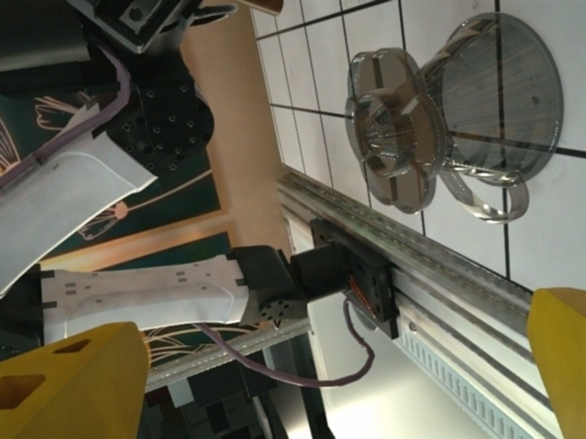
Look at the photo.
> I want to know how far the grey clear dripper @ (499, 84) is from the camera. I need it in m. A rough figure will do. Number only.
0.25
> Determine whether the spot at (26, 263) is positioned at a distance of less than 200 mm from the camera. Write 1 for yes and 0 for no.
0
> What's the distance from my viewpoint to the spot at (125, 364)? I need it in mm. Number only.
92
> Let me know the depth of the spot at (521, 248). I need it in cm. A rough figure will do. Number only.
30
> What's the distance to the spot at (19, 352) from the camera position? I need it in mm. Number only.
398
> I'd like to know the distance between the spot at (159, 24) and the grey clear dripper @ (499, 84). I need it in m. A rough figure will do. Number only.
0.17
